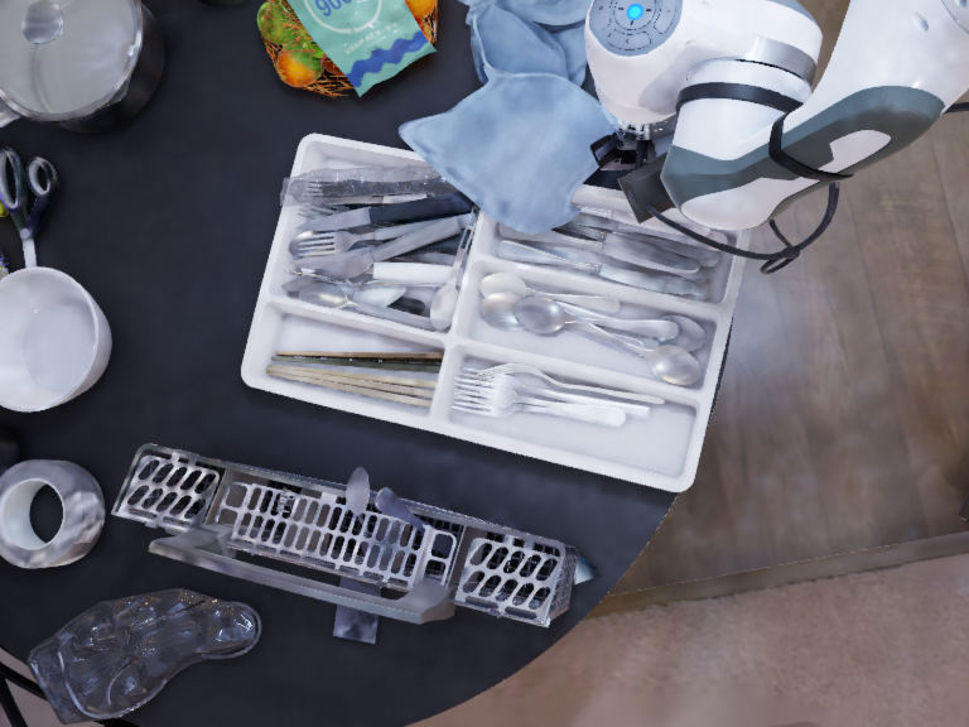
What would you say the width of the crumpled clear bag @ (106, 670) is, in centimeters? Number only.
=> 10.8
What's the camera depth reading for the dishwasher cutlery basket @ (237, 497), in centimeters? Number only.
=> 114.3
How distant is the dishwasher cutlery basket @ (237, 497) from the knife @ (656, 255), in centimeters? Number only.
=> 50.7
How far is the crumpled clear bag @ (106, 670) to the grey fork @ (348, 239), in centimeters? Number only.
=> 54.6
